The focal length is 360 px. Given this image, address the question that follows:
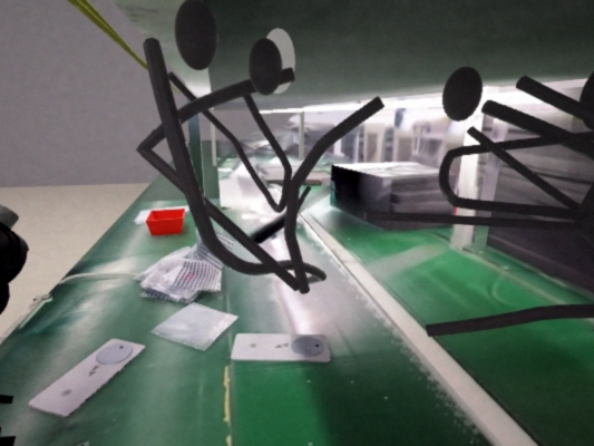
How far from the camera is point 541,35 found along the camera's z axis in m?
0.319

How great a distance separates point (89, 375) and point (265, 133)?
0.504 m

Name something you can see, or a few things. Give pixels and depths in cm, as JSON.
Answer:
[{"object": "white rectangular panel", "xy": [96, 371], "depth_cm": 53.5}]

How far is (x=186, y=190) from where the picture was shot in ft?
0.503

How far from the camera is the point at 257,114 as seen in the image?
227mm

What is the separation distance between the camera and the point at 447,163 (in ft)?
0.899

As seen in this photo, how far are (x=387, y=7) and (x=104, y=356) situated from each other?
0.608 m

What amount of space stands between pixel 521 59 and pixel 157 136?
472mm

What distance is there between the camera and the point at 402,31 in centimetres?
29.8

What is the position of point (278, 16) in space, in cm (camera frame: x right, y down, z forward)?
(-1.3, -13.9, 24.5)

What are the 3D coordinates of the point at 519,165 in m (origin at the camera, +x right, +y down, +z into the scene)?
(0.140, -0.036, 0.238)

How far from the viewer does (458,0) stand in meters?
0.218

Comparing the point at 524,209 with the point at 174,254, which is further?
the point at 174,254

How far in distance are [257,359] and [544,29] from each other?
529mm

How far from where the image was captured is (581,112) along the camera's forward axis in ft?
0.530

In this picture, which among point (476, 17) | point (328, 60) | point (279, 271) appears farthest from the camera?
point (328, 60)

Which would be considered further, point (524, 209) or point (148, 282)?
point (148, 282)

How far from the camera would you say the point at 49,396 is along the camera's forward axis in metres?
0.485
